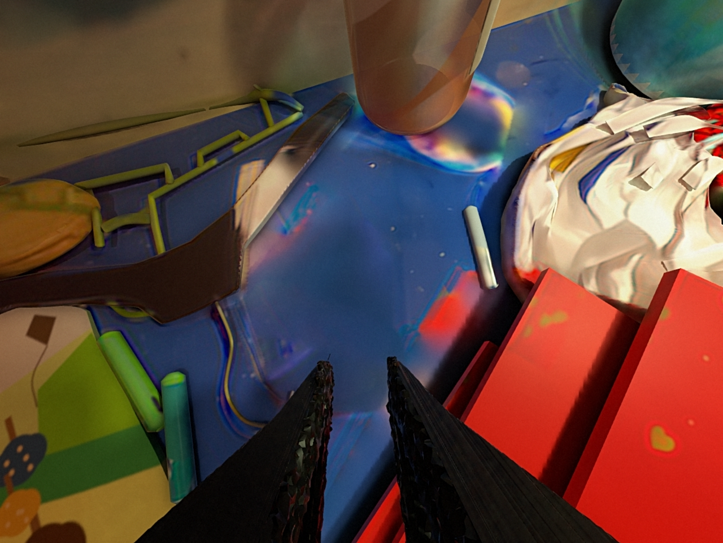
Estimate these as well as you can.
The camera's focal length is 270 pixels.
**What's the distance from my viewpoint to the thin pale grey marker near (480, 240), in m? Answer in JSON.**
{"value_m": 0.191}

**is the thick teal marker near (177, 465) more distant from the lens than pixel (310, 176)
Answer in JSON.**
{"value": false}

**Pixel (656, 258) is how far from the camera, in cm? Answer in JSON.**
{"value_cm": 15.6}

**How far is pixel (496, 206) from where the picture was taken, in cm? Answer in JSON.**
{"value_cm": 20.4}

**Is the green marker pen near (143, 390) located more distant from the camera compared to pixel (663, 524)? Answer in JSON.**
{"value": true}

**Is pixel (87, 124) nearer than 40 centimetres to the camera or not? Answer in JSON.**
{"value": true}

